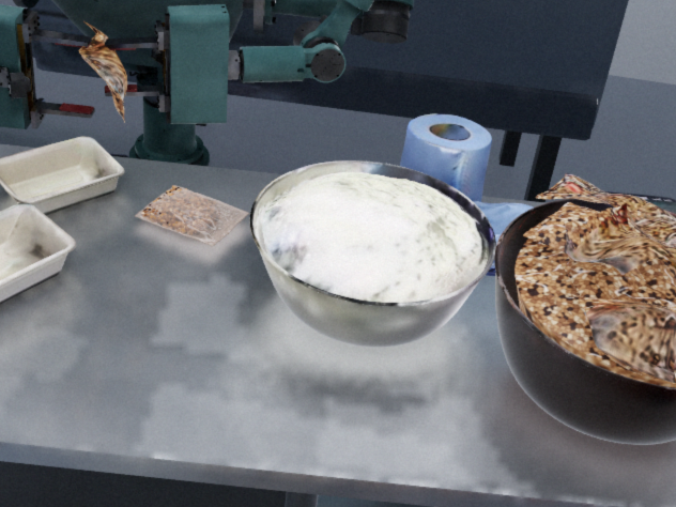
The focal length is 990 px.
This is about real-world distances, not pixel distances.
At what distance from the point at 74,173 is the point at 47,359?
426 millimetres

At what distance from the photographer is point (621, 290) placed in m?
1.137

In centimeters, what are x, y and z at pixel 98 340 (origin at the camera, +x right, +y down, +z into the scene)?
(-30.4, 11.1, 126.4)

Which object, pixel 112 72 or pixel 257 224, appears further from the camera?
pixel 257 224

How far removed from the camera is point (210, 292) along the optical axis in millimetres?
1363

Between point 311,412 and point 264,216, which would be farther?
point 264,216

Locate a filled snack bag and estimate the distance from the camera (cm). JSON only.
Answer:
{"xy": [92, 56], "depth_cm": 118.9}

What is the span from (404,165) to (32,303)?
0.559 m

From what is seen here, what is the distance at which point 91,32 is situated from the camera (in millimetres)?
1641

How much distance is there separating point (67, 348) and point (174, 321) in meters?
0.141

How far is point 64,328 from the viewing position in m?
1.275

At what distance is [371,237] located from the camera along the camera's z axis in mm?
1244

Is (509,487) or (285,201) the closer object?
(509,487)

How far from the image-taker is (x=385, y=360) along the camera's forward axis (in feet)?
4.221

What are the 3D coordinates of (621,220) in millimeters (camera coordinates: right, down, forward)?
(342, -39, 1199)

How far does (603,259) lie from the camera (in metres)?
1.109

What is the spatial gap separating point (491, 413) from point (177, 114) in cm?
55.5

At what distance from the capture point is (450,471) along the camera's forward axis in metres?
1.147
